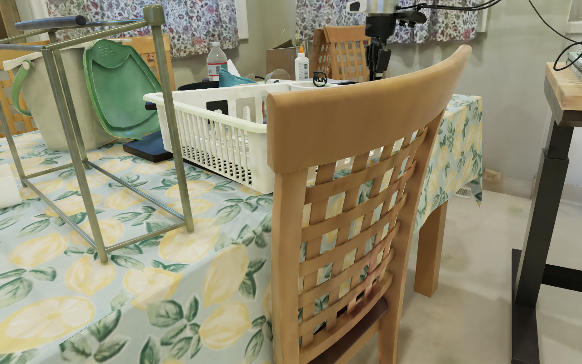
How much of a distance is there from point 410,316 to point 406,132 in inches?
42.35

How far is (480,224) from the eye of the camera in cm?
196.8

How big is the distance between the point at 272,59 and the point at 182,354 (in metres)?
2.16

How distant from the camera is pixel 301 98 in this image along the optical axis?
14.42 inches

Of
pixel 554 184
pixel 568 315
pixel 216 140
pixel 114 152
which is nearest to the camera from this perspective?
pixel 216 140

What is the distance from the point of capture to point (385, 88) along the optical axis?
1.373ft

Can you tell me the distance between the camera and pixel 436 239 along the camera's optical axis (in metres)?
1.38

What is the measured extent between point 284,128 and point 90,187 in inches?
18.81

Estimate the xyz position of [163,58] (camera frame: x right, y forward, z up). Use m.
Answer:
(-0.144, 0.443, 0.139)

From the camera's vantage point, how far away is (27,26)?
1.872 ft

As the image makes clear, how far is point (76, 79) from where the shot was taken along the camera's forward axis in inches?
32.87

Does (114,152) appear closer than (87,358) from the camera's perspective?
No

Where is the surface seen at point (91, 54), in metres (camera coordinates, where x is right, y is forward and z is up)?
(-0.422, 0.828, 0.269)

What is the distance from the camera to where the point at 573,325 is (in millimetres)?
1323

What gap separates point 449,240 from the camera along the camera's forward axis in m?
1.84

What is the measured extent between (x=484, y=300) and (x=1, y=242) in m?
1.49

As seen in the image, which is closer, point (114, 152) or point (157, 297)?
point (157, 297)

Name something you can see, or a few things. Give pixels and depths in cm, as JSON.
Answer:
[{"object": "chair", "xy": [333, 37], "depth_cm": 214.8}, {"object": "white dish rack", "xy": [187, 103], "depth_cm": 76.1}, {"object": "wire stand", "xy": [150, 18], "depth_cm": 42.0}]
